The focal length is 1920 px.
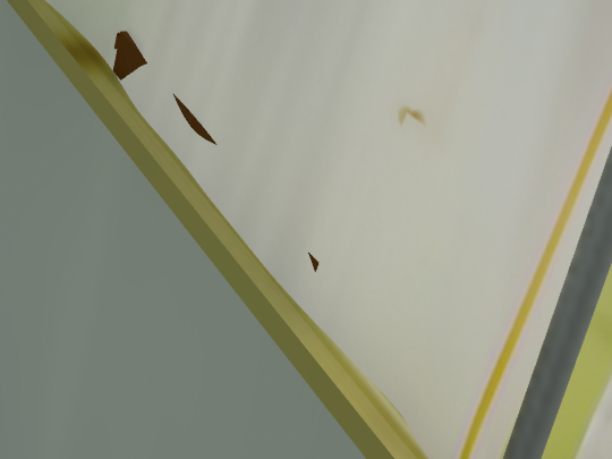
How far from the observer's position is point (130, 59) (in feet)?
5.92

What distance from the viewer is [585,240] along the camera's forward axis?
118.6 cm

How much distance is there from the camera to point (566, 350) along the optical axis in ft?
4.01

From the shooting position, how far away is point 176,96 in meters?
1.73

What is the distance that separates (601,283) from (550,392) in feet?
0.28

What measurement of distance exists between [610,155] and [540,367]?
15.7 cm

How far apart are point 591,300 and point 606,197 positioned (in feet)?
0.24

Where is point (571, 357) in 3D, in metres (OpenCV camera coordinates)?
(0.170, 0.082, 1.225)

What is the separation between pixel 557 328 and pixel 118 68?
731 millimetres

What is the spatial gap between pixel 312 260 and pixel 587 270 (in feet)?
1.30

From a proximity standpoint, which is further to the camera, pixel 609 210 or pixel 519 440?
pixel 519 440

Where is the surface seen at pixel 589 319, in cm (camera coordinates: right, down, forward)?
(17.9, 5.7, 121.4)

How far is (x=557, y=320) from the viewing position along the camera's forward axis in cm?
121.6

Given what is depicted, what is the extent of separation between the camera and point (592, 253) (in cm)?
118.5

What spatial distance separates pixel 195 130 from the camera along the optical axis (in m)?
1.70

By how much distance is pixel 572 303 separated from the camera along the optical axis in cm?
120.5

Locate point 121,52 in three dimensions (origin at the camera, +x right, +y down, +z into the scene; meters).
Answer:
(-0.175, -0.168, 1.820)

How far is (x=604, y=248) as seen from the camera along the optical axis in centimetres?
118.2
